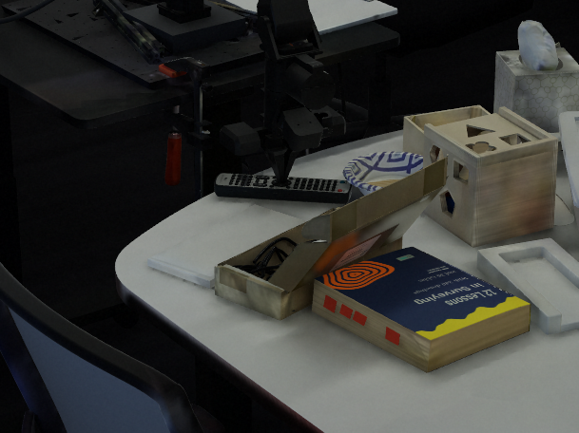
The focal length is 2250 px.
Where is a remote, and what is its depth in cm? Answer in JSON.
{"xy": [253, 189], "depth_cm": 335.3}
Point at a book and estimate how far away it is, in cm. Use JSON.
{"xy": [421, 328], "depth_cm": 287.9}
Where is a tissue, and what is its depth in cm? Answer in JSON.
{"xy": [531, 33], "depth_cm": 346.5}
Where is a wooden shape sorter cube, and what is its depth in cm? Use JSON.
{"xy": [526, 194], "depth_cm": 321.4}
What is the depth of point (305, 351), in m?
2.923
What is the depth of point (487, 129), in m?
3.271
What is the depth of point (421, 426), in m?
2.743
